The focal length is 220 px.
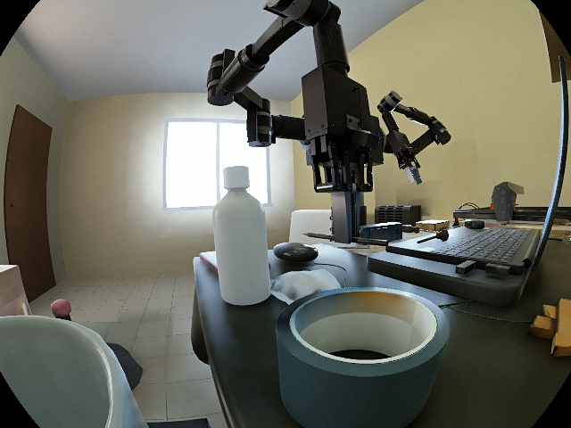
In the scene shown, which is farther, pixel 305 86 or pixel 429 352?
pixel 305 86

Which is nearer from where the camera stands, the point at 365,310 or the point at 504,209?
the point at 365,310

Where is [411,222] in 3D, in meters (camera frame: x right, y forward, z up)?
(0.935, 1.484, -0.063)

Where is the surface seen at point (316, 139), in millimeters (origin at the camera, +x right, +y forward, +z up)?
(36, 254, 88)

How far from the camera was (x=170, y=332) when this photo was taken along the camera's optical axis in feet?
4.310

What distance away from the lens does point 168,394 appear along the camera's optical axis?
0.720 meters

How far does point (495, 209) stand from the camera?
0.545 m

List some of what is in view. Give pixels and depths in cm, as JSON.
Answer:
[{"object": "black laser engraver machine", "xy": [504, 200], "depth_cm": 50.9}, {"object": "black laptop", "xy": [502, 250], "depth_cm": 20.4}, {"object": "blue tape roll", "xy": [339, 393], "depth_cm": 6.1}, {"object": "white bottle", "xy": [248, 211], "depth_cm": 21.8}]

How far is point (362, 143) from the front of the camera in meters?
0.235

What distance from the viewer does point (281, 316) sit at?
0.355 ft

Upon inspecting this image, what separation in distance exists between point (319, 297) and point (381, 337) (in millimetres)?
54

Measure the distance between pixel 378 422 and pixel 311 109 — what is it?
285 mm

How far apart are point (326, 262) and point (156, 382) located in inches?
44.87

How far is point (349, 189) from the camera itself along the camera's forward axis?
0.835ft

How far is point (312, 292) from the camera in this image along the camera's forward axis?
0.204 m

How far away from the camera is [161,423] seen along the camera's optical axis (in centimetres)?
18.5

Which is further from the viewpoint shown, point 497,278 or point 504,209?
point 504,209

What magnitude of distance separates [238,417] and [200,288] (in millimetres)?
215
